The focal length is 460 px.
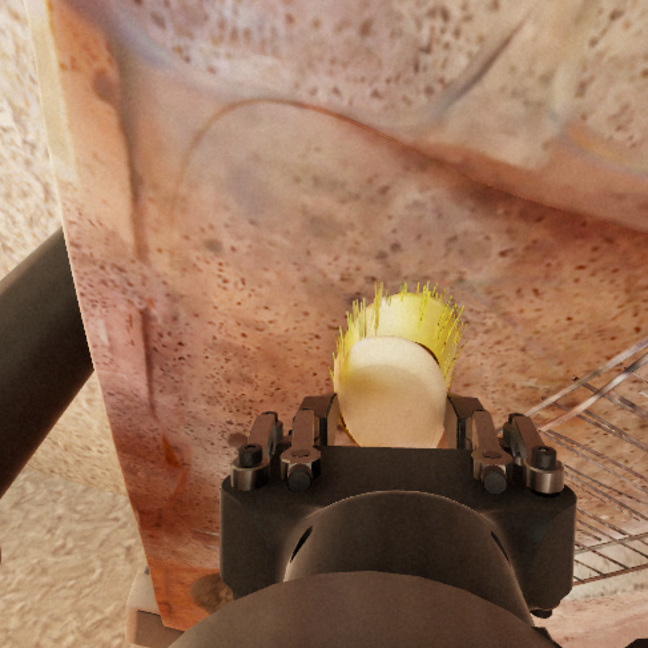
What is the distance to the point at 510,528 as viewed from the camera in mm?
105

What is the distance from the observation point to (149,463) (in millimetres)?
418

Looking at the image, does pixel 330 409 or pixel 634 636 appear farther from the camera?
pixel 634 636

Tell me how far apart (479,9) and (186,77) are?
0.103 meters

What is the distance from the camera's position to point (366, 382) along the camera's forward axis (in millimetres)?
196

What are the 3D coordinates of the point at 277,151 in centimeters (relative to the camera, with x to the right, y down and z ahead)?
(-1.7, -6.9, 17.8)

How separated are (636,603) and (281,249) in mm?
504

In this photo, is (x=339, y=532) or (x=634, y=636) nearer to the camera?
(x=339, y=532)

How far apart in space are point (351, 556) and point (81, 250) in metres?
0.219

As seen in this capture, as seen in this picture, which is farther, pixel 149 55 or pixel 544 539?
pixel 149 55

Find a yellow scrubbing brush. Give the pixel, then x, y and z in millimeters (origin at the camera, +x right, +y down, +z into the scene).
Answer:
[381,398], at (27, 31, 205)

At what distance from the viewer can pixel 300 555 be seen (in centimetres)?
9.5

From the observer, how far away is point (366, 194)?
0.188m

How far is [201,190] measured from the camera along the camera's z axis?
20.1 cm

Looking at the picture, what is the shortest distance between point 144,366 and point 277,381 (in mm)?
85

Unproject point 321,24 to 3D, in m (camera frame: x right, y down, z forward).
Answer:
(0.000, -0.096, 0.139)

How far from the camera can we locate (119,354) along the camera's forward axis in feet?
1.001

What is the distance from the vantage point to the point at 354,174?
7.13 inches
